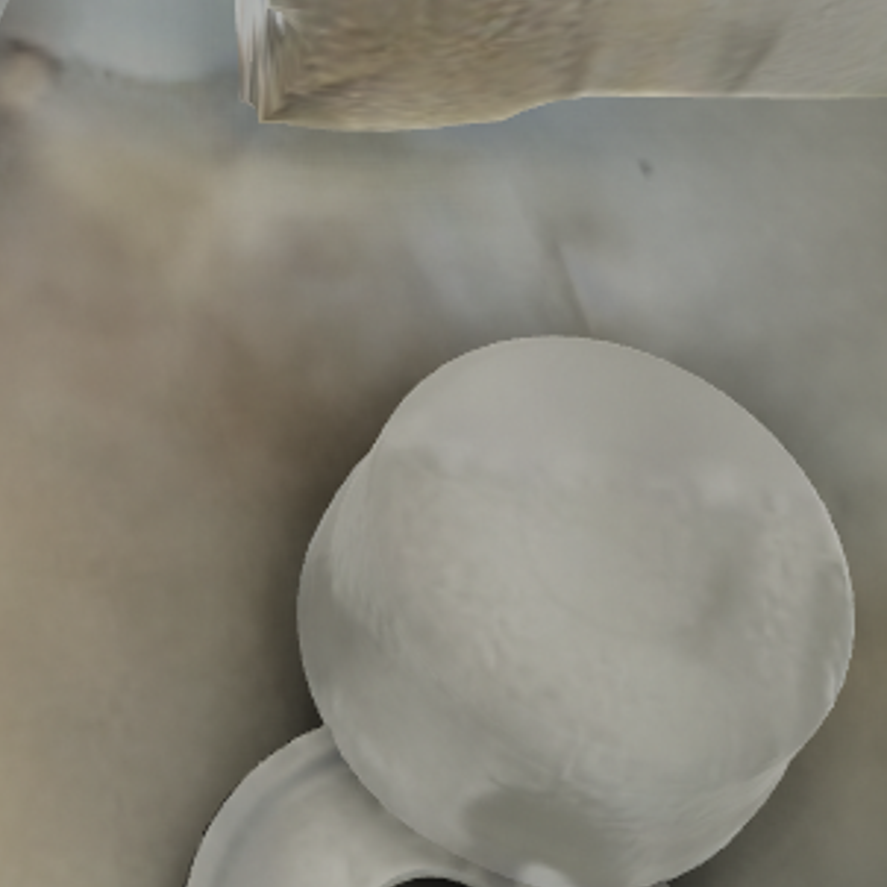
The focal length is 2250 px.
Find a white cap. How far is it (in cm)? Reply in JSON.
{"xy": [474, 591], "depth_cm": 22.0}
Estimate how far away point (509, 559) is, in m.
0.223
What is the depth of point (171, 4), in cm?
29.0
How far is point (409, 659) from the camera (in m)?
0.217
